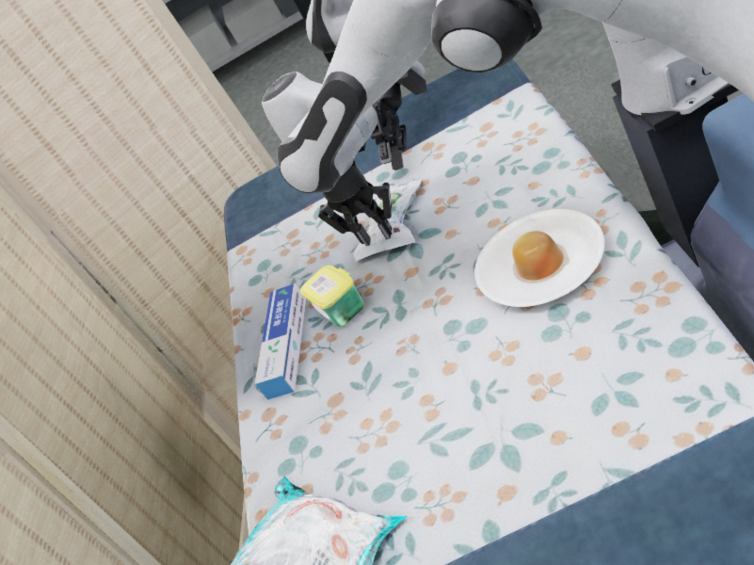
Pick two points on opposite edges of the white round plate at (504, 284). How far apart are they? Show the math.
Physical size ≈ 20.3 cm
Opposite edges: (479, 288), (600, 227)
Apparent size = √((600 − 479)² + (288 − 227)²) = 136 px
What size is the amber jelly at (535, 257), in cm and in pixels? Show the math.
Physical size ≈ 8.3 cm
Opposite edges: (513, 257), (567, 257)
Apparent size = 567 − 513 = 54 px
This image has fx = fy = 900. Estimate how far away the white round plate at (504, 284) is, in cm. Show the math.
Depth = focal length × physical size ÷ apparent size = 900 × 20.3 ÷ 136 = 134.3 cm
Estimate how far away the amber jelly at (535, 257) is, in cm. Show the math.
Depth = focal length × physical size ÷ apparent size = 900 × 8.3 ÷ 54 = 138.3 cm
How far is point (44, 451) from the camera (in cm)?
162.9
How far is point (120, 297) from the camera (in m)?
2.029
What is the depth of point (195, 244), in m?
2.107
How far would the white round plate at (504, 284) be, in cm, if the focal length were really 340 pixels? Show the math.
Depth = focal length × physical size ÷ apparent size = 340 × 20.3 ÷ 136 = 50.8 cm
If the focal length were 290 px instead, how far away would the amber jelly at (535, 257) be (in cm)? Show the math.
Depth = focal length × physical size ÷ apparent size = 290 × 8.3 ÷ 54 = 44.6 cm
